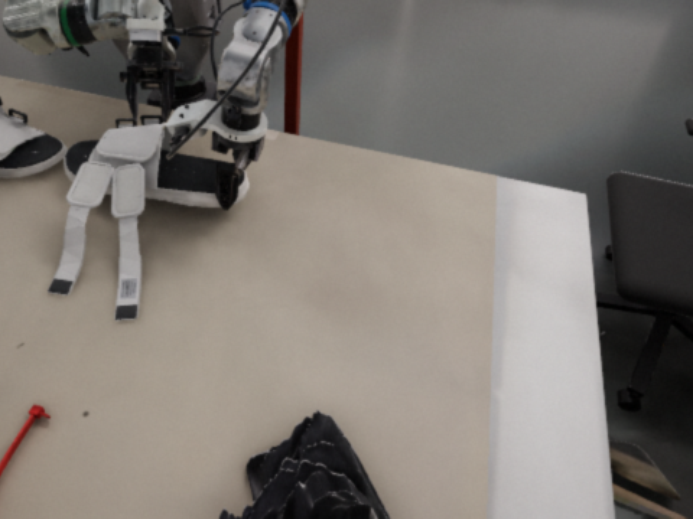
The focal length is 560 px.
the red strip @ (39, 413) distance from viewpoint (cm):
53.8
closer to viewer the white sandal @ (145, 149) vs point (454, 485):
point (454, 485)
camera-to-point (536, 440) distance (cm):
58.3
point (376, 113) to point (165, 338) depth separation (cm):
181.2
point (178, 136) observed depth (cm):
66.4
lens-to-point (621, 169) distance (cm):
229.1
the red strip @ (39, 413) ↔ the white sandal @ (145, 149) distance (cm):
36.1
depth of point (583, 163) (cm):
229.8
